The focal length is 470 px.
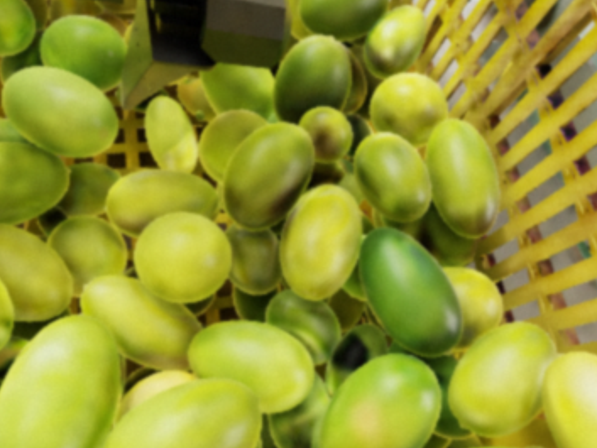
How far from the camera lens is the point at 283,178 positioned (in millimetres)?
211

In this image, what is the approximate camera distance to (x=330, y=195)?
0.227 meters

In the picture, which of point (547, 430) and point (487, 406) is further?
point (547, 430)

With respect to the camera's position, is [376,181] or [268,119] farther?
[268,119]

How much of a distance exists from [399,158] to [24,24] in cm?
22.2

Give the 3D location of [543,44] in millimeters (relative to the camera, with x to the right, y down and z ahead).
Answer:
(105, -77, 198)

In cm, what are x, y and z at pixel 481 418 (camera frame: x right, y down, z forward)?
(7.2, 7.6, 18.0)

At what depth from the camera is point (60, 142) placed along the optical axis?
245 mm

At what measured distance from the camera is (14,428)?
0.156 meters

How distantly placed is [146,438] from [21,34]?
23.6cm

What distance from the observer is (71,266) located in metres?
0.246

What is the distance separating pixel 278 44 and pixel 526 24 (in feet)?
0.364

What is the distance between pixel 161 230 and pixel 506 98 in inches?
6.74

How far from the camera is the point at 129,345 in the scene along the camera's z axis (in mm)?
213

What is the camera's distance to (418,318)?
0.194m

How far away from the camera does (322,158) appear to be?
0.238m

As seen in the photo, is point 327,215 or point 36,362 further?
point 327,215
